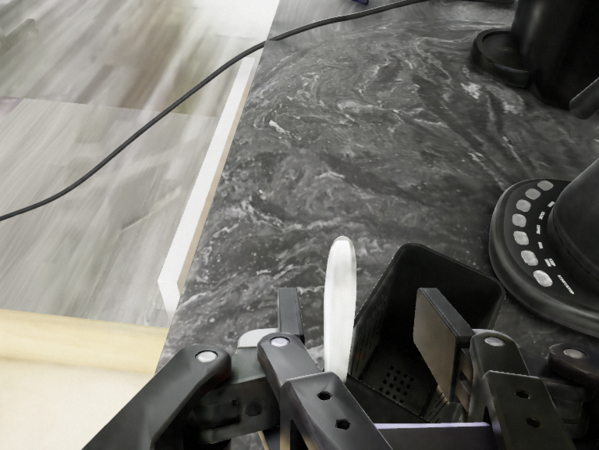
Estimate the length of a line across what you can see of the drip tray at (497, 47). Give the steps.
Real size ≈ 6.7 cm
Opposite edges: (478, 70), (520, 51)
Apparent size = √((520 - 478)² + (70 - 51)²) = 46 px
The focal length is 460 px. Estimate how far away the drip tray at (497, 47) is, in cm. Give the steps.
Depth = focal length × real size / apparent size = 460 × 6.7 / 46 = 67.0 cm
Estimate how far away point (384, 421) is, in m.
0.21
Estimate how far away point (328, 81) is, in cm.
59.6
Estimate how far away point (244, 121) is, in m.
0.53
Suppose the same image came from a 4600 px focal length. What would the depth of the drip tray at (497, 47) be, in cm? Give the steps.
Depth = focal length × real size / apparent size = 4600 × 6.7 / 46 = 670.0 cm
